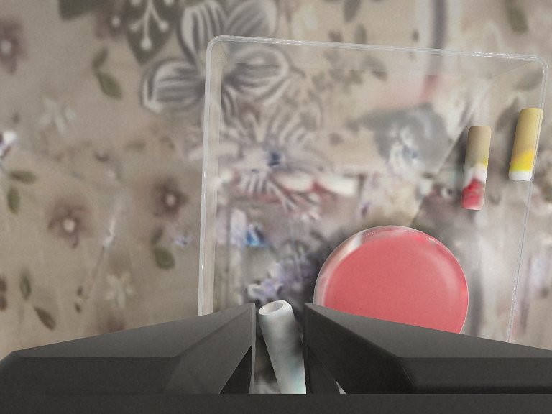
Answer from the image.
Tell me the distance between the camera and the spot at column 66, row 137.
around 10.8 centimetres
Estimate the distance between the camera and the small beige cylinder at column 479, row 168.
around 10.2 centimetres
Is distance camera to the spot at column 292, row 358 smaller than 7 centimetres? Yes or no?
no
